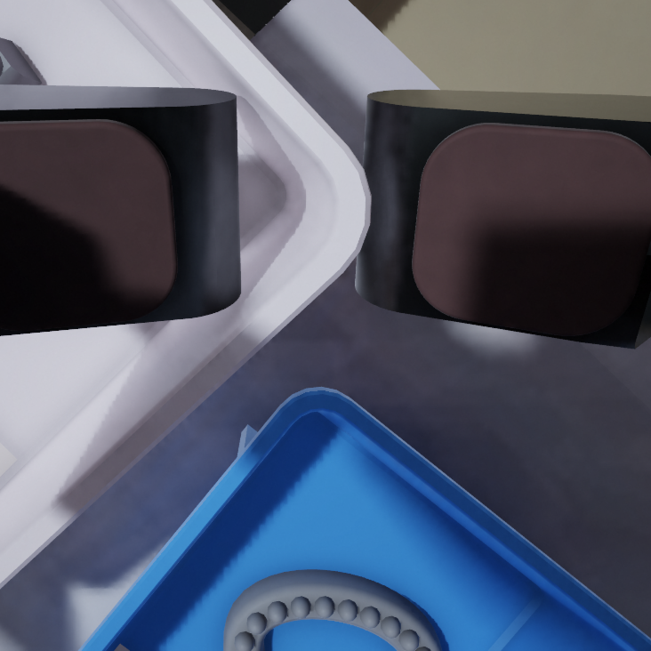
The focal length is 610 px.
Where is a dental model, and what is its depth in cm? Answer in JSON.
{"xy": [290, 604], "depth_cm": 21.8}
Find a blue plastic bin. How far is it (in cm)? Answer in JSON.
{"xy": [314, 513], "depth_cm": 22.7}
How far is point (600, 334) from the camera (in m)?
0.09
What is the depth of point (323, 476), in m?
0.23
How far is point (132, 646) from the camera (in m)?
0.23
